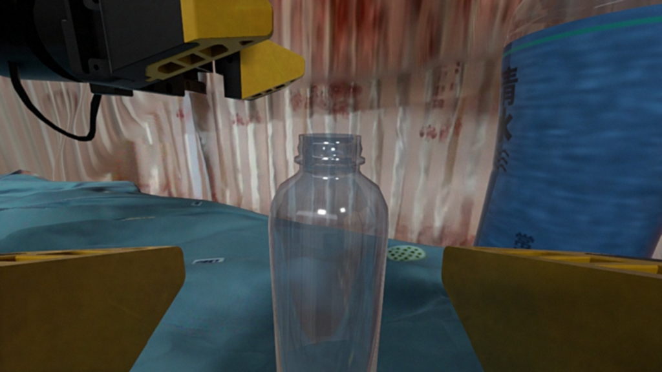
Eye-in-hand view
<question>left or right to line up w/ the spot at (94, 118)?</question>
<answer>Left.</answer>
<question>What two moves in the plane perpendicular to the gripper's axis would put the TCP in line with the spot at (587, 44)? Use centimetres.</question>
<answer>Go 11.6 centimetres right and 8.2 centimetres up.</answer>
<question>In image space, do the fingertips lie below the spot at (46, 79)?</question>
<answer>Yes.</answer>
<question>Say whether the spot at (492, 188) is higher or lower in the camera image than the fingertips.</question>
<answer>The spot at (492, 188) is higher in the camera image.</answer>
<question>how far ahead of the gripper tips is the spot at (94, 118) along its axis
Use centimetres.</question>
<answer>The spot at (94, 118) is 10.6 centimetres ahead.</answer>
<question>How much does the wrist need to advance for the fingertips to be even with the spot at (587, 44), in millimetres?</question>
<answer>Approximately 33 millimetres.</answer>
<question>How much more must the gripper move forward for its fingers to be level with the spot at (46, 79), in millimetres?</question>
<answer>The spot at (46, 79): 101 millimetres.</answer>
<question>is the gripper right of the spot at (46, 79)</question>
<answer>Yes.</answer>
